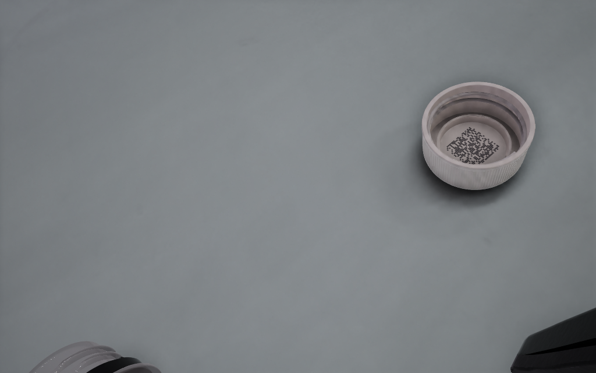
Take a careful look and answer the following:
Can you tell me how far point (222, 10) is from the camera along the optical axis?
0.675ft

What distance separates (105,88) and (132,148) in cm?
3.6

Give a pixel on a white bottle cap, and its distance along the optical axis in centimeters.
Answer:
[463,149], 14.8 centimeters

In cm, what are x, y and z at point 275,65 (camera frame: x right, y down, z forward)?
(-0.9, -4.6, 18.3)

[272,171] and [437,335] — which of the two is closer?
[437,335]

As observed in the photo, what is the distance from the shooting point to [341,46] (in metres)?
0.18

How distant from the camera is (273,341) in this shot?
0.435ft

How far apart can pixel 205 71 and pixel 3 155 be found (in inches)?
3.38

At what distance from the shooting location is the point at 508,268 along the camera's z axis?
129 millimetres

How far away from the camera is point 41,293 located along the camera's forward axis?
155 millimetres

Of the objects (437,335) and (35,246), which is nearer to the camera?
(437,335)

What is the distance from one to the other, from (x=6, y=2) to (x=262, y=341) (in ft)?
0.73

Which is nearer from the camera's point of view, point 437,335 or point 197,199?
point 437,335

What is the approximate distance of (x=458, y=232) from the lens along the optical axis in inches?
5.39

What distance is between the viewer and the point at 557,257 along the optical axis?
128mm

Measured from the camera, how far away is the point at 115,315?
0.15 m

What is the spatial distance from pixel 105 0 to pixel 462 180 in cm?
18.5

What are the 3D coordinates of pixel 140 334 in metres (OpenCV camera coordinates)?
(-0.046, 0.043, 0.141)
